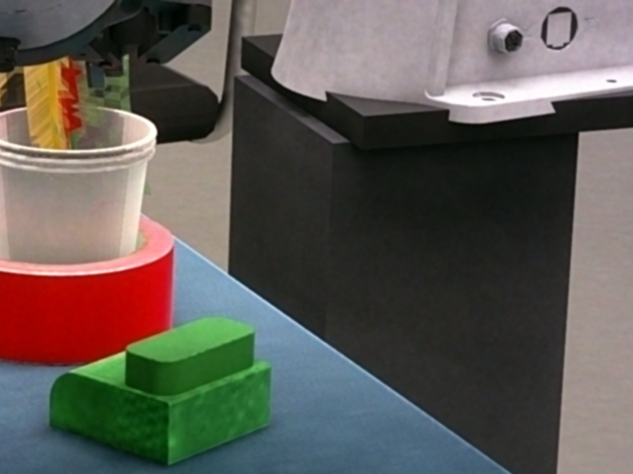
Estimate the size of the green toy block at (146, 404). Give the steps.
Real size ≈ 7.9 cm
Opposite edges: (75, 433), (259, 360)
Size in pixels = √((259 − 75)² + (433 − 360)²) = 198 px
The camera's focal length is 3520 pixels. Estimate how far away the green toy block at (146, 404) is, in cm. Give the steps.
Distance = focal length × real size ÷ size in pixels = 3520 × 7.9 ÷ 198 = 140.4 cm
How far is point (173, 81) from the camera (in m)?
2.821
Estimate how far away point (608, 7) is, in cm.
184.8
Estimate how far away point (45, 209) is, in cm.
146.5
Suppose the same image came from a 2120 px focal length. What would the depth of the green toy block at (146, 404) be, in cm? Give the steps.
Distance = focal length × real size ÷ size in pixels = 2120 × 7.9 ÷ 198 = 84.6 cm
